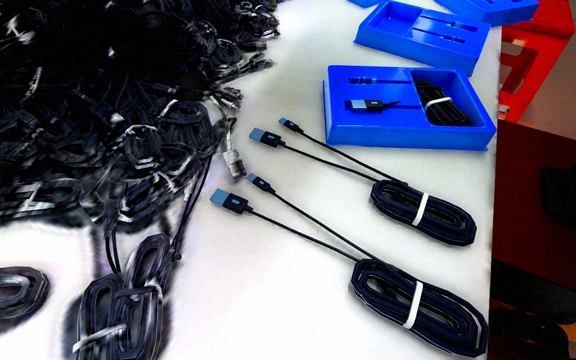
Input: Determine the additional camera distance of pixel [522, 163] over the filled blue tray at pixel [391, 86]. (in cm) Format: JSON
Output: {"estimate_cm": 54.9}
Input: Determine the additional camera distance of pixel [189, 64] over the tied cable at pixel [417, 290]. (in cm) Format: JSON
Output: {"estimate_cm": 13.1}
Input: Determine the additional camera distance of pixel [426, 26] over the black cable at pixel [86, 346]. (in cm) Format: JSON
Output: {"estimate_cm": 19.4}
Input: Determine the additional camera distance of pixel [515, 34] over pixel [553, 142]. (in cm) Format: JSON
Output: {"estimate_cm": 22.0}
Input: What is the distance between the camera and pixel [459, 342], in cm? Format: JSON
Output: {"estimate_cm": 15.6}
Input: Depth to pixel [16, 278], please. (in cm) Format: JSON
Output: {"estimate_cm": 17.1}
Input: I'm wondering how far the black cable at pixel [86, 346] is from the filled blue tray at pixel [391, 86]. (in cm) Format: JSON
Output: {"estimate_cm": 30.4}
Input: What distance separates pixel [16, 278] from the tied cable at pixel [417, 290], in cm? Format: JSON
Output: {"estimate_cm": 24.6}
